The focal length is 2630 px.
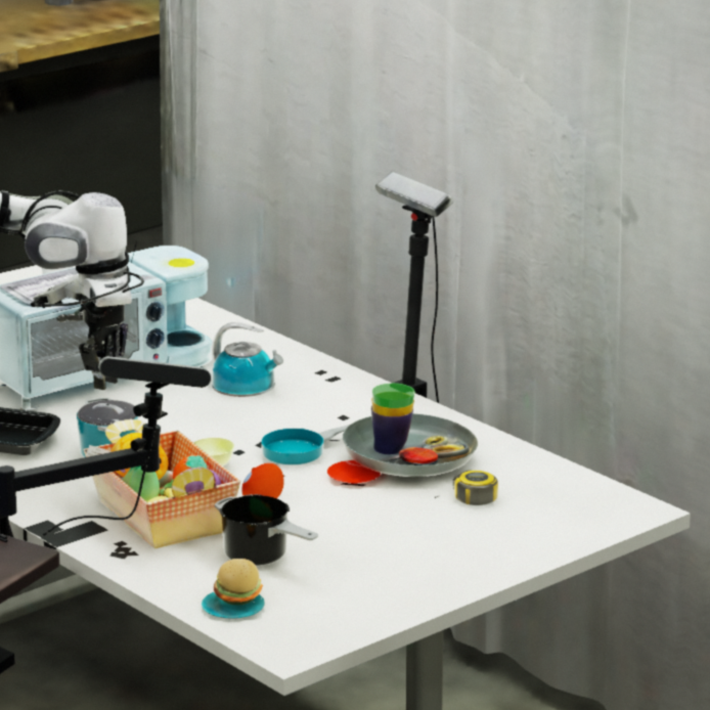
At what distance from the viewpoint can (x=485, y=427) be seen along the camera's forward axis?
16.179 ft

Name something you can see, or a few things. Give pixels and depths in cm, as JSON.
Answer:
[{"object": "teal frying pan", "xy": [298, 446], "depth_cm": 484.5}, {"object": "black saucepan", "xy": [253, 525], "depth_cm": 435.4}, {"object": "teal toy kettle", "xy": [232, 375], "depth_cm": 506.0}, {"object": "toy burger", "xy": [239, 587], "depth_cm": 423.1}, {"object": "black baking tray", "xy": [16, 431], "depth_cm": 491.3}, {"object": "purple cup", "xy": [397, 437], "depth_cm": 476.6}]

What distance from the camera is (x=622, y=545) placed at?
4486 millimetres

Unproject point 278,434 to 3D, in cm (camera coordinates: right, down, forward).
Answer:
(-14.1, 14.6, 485.9)

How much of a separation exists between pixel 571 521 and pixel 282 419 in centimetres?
67.6

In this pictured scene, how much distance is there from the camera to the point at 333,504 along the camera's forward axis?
4.618 meters

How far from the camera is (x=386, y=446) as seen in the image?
4774mm

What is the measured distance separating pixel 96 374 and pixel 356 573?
67.5 centimetres

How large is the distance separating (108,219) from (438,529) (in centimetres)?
79.4

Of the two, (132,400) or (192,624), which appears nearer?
(192,624)

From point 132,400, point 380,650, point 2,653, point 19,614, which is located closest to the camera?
point 380,650

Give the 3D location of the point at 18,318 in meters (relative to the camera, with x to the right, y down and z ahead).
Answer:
(-0.629, -0.068, 4.925)

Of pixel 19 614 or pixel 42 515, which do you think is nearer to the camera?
pixel 42 515

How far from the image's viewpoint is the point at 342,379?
16.895ft

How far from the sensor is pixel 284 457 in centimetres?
476.4

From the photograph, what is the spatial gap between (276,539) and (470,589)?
0.335 metres

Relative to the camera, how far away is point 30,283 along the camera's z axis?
5.064m

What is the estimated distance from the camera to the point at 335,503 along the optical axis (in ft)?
15.163
